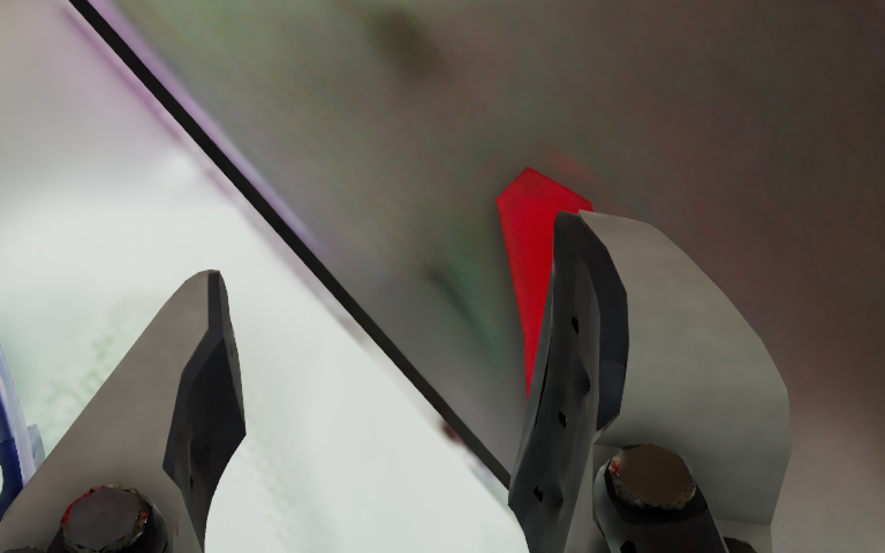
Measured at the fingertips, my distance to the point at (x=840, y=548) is 16.2 cm.
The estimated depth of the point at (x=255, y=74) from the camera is 18.0 cm.
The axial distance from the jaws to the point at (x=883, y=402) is 4.3 cm.
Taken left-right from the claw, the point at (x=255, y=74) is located 2.8 cm to the left.
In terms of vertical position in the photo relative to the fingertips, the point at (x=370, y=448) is further down.
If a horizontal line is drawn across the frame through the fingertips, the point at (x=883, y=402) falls below it.
